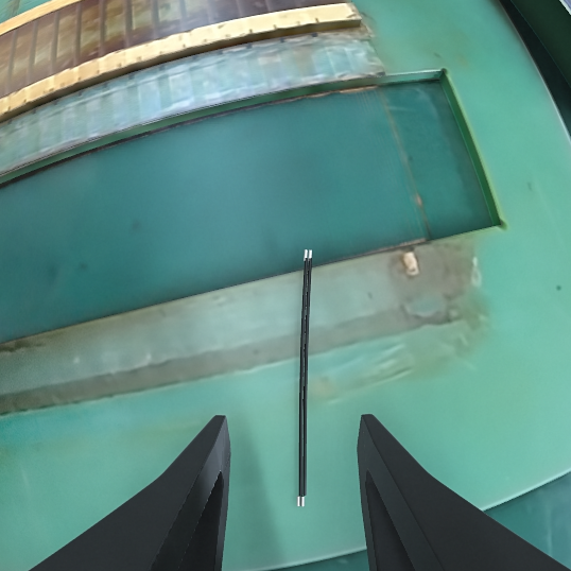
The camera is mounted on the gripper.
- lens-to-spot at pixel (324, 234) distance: 5.7 inches
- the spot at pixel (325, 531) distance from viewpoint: 4.9 inches
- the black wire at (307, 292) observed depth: 5.3 inches
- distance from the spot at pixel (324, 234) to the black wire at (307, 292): 0.9 inches
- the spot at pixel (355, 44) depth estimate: 5.8 inches
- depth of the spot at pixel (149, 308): 5.3 inches
